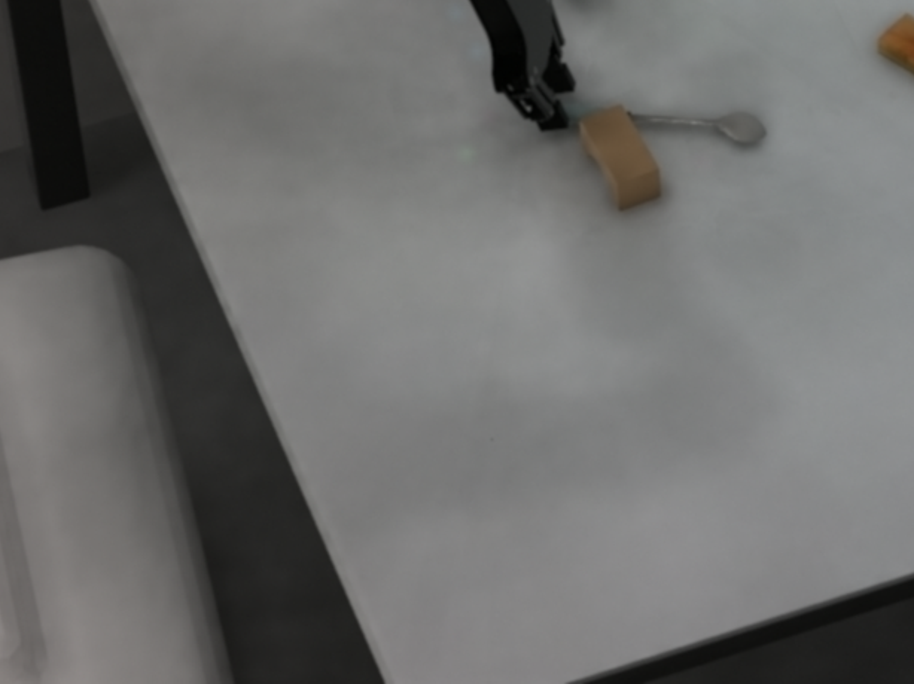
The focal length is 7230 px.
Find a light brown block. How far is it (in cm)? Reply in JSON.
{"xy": [634, 189], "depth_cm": 447.5}
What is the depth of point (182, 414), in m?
5.372
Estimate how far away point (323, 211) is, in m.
4.503
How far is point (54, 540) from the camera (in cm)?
489.5
